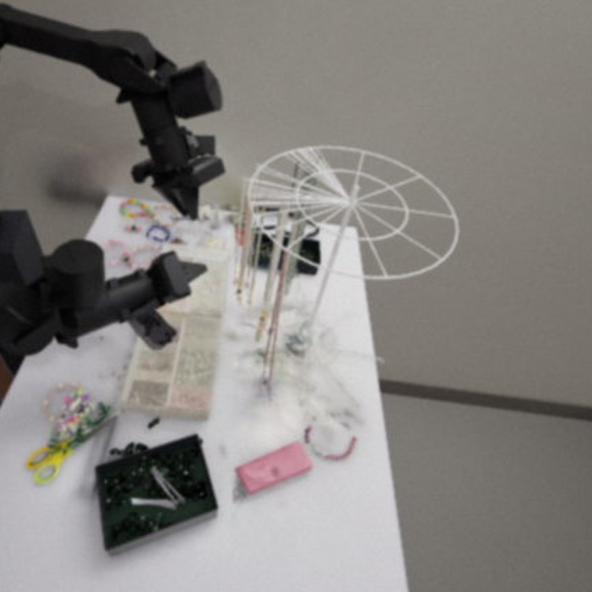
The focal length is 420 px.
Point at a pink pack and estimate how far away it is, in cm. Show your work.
Position in the image: (277, 466)
Edge pixels: (238, 483), (306, 454)
Span in pixels = √((306 - 238)² + (483 - 454)²) = 74 px
Actual span ≈ 10.5 cm
Distance from the camera = focal length · actual span / span in pixels = 420 · 10.5 / 74 = 59.6 cm
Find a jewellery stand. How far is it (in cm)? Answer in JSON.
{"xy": [300, 342], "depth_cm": 74.5}
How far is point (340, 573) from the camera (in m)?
0.53
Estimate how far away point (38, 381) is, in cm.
67.9
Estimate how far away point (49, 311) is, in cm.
49.7
